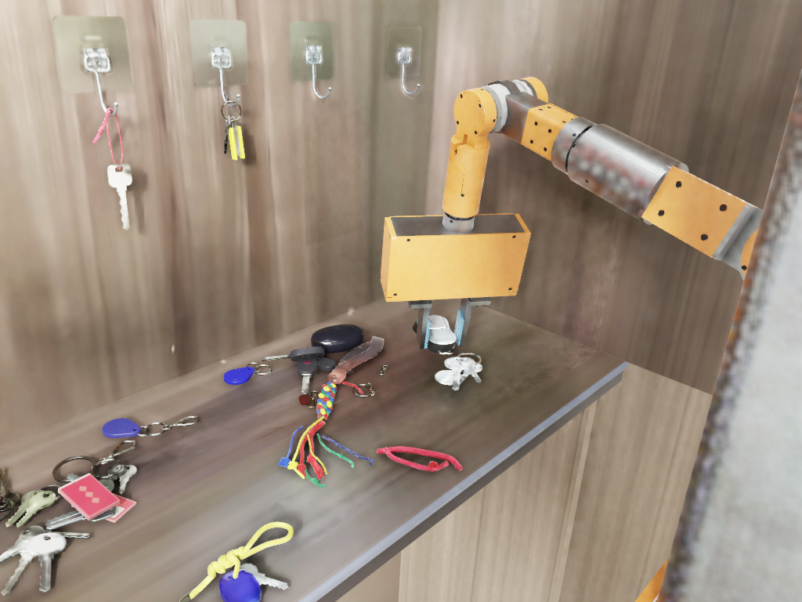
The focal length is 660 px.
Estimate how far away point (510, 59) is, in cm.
86.3
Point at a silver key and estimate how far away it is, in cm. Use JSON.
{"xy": [121, 473], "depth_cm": 61.5}
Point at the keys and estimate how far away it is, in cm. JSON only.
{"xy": [234, 582], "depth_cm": 50.2}
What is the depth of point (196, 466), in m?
0.638
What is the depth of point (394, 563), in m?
1.297
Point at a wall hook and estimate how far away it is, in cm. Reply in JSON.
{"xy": [106, 48], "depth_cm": 61.1}
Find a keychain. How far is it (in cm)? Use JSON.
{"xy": [123, 427], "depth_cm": 67.9}
